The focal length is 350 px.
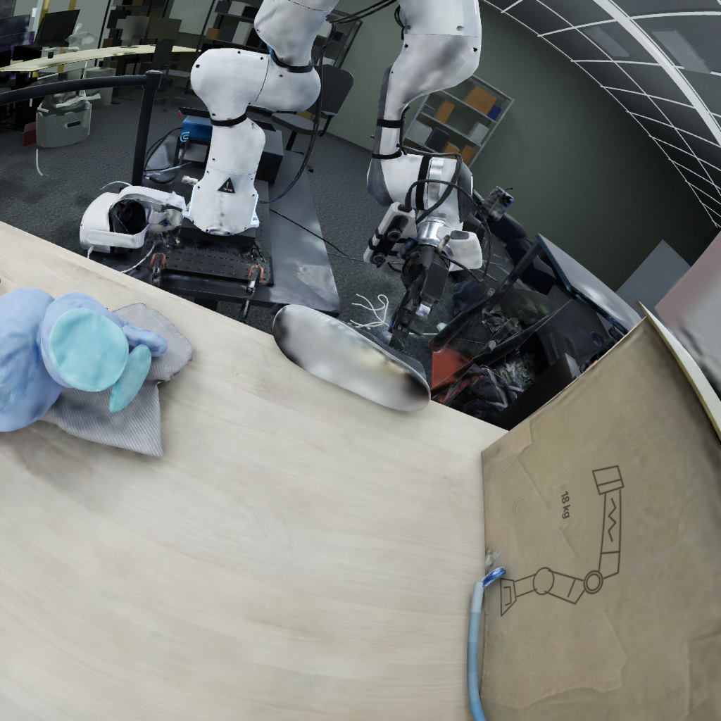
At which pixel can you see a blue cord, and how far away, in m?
(472,696), 0.254 m

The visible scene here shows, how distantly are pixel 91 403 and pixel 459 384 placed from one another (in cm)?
163.0

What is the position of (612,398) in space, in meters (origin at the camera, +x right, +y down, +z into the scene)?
(0.268, 0.040, 0.309)

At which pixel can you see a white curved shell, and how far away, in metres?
[101, 232], 0.532 metres

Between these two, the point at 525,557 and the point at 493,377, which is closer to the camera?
the point at 525,557

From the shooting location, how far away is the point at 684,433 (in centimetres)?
20.9

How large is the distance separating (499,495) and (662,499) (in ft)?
0.797

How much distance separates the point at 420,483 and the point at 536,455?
0.155m

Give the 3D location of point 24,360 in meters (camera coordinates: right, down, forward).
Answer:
(-0.271, 0.000, 0.193)

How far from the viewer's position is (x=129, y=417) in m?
0.314

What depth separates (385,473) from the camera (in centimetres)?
42.9

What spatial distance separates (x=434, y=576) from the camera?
35.9cm

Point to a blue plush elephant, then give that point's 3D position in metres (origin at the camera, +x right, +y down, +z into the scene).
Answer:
(95,344), at (-0.213, -0.013, 0.228)

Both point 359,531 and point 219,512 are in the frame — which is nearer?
point 219,512

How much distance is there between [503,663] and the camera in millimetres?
269

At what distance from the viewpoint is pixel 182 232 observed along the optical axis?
66.3 cm

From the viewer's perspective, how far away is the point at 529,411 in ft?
4.225

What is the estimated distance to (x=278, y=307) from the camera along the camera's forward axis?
70.5cm

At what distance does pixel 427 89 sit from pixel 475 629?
0.703 metres

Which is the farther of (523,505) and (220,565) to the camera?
(523,505)
